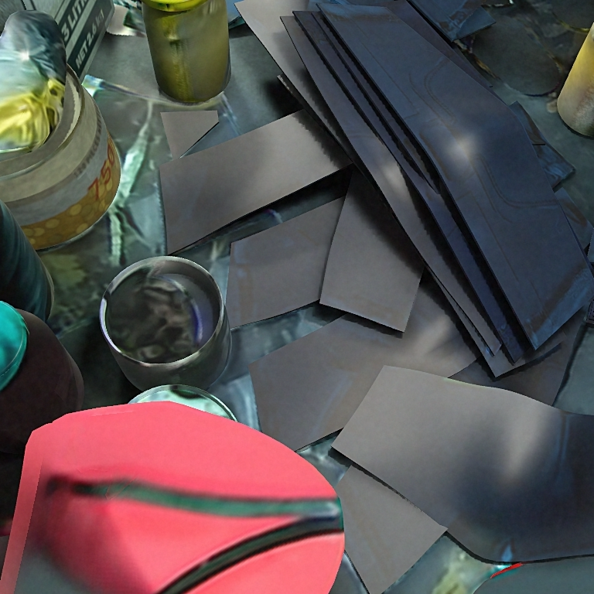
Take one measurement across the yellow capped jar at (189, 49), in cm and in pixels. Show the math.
True span ~ 6.9 cm
Opposite edges: (150, 53), (229, 47)
Apparent span = sqrt((229 - 150)**2 + (53 - 47)**2) = 79 px
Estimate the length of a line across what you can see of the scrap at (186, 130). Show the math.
True span ~ 4.9 cm
Opposite edges: (166, 136), (218, 122)
Apparent span = sqrt((218 - 166)**2 + (136 - 122)**2) = 54 px
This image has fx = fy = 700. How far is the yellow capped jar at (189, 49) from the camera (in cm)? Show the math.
Distance = focal length * true span / apparent span = 700 * 6.9 / 79 = 61.1 cm
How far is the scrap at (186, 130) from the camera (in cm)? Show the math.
Distance = focal length * true span / apparent span = 700 * 4.9 / 54 = 63.5 cm
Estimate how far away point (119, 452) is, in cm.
38.7
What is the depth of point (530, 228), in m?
0.501
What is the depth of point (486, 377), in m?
0.510
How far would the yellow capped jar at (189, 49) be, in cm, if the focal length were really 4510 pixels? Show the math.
Distance = focal length * true span / apparent span = 4510 * 6.9 / 79 = 393.9 cm
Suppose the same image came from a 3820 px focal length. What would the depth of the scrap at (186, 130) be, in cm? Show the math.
Distance = focal length * true span / apparent span = 3820 * 4.9 / 54 = 346.6 cm
